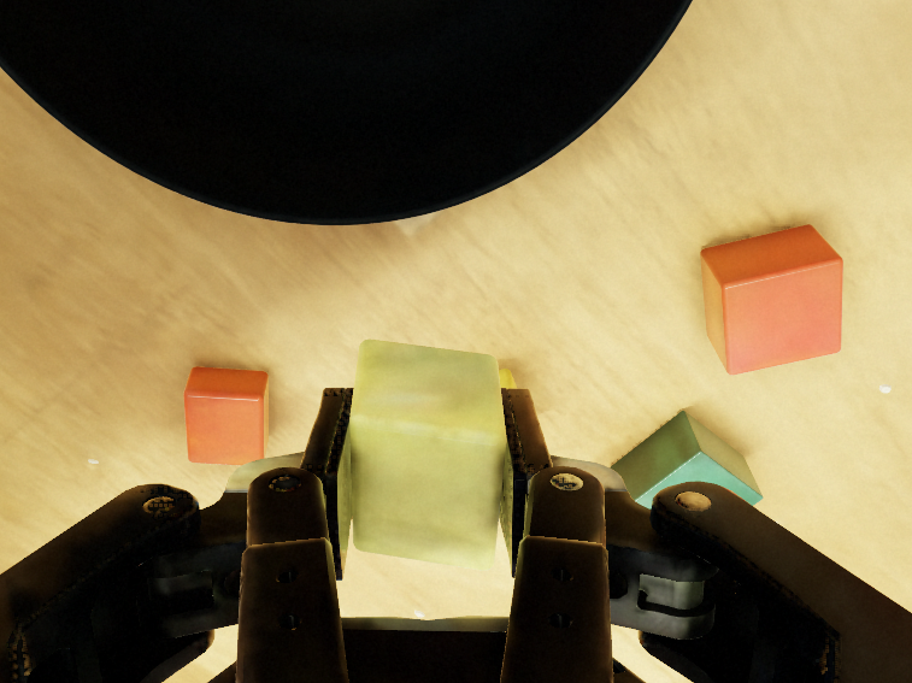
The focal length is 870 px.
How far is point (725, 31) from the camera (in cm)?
25.5
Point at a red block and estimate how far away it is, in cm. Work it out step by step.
Pixel: (798, 296)
Edges: (704, 313), (843, 284)
Size in the image = √((843 - 704)² + (313 - 284)²) = 142 px
True size ≈ 4.5 cm
Depth = focal length · true size / size in the image = 870 · 4.5 / 142 = 27.6 cm
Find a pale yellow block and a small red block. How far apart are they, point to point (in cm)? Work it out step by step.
Pale yellow block: pixel (405, 411), depth ≈ 15.6 cm
Small red block: pixel (212, 424), depth ≈ 30.9 cm
Gap in the image plane ≈ 7.4 cm
Depth gap = 30.9 - 15.6 = 15.3 cm
Distance = √(gap in the image plane² + depth gap²) = √(7.4² + 15.3²) = 17.0 cm
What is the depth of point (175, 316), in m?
0.304
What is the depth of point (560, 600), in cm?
10.4
